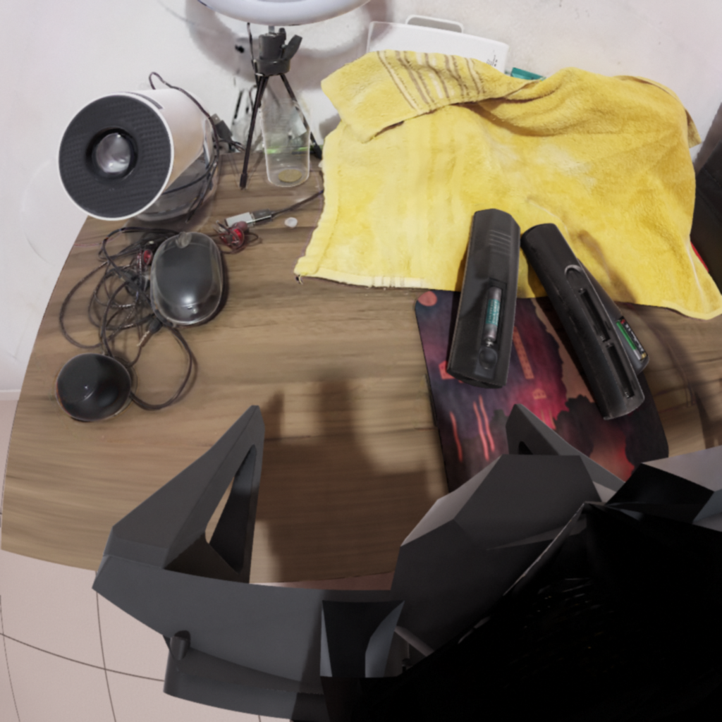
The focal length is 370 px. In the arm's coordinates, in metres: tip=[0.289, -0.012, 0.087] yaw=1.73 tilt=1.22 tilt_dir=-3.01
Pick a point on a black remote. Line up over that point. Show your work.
Black remote: at (469, 362)
Where the gripper would land: (363, 472)
Gap right in the picture ≈ 0.073 m
Gap up in the picture ≈ 0.072 m
Picture right, in the arm's axes = (cos(yaw), sin(yaw)) = (cos(1.73), sin(1.73)) = (-0.159, 0.987)
Picture up, in the arm's axes = (-sin(yaw), cos(yaw)) = (-0.987, -0.159)
Move = gap right * picture right + gap up * picture up = 0.073 * (-0.159, 0.987) + 0.072 * (-0.987, -0.159) = (-0.083, 0.061) m
Goal = tip + move = (0.289, -0.012) + (-0.083, 0.061) = (0.206, 0.049) m
Length of the move = sqrt((-0.083)^2 + 0.061^2) = 0.103 m
Lined up to begin with (within 0.02 m)? 0.103 >= 0.02, so no
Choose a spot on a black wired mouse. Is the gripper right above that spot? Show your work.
Black wired mouse: at (173, 285)
Where the gripper would land: (363, 472)
Gap right in the picture ≈ -0.151 m
Gap up in the picture ≈ 0.126 m
Picture right, in the arm's axes = (cos(yaw), sin(yaw)) = (cos(1.73), sin(1.73)) = (-0.159, 0.987)
Picture up, in the arm's axes = (-sin(yaw), cos(yaw)) = (-0.987, -0.159)
Move = gap right * picture right + gap up * picture up = -0.151 * (-0.159, 0.987) + 0.126 * (-0.987, -0.159) = (-0.100, -0.169) m
Goal = tip + move = (0.289, -0.012) + (-0.100, -0.169) = (0.189, -0.181) m
Length of the move = sqrt((-0.100)^2 + (-0.169)^2) = 0.196 m
Lined up (within 0.02 m)? 0.196 >= 0.02, so no
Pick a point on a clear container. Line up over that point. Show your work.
Clear container: at (288, 132)
Where the gripper would land: (363, 472)
Gap right in the picture ≈ -0.079 m
Gap up in the picture ≈ 0.294 m
Picture right, in the arm's axes = (cos(yaw), sin(yaw)) = (cos(1.73), sin(1.73)) = (-0.159, 0.987)
Picture up, in the arm's axes = (-sin(yaw), cos(yaw)) = (-0.987, -0.159)
Move = gap right * picture right + gap up * picture up = -0.079 * (-0.159, 0.987) + 0.294 * (-0.987, -0.159) = (-0.278, -0.125) m
Goal = tip + move = (0.289, -0.012) + (-0.278, -0.125) = (0.011, -0.137) m
Length of the move = sqrt((-0.278)^2 + (-0.125)^2) = 0.305 m
Lined up to begin with (within 0.02 m)? 0.305 >= 0.02, so no
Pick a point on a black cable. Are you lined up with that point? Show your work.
Black cable: at (156, 325)
Where the gripper would land: (363, 472)
Gap right in the picture ≈ -0.167 m
Gap up in the picture ≈ 0.103 m
Picture right, in the arm's axes = (cos(yaw), sin(yaw)) = (cos(1.73), sin(1.73)) = (-0.159, 0.987)
Picture up, in the arm's axes = (-sin(yaw), cos(yaw)) = (-0.987, -0.159)
Move = gap right * picture right + gap up * picture up = -0.167 * (-0.159, 0.987) + 0.103 * (-0.987, -0.159) = (-0.075, -0.181) m
Goal = tip + move = (0.289, -0.012) + (-0.075, -0.181) = (0.214, -0.193) m
Length of the move = sqrt((-0.075)^2 + (-0.181)^2) = 0.196 m
Lined up (within 0.02 m)? 0.196 >= 0.02, so no
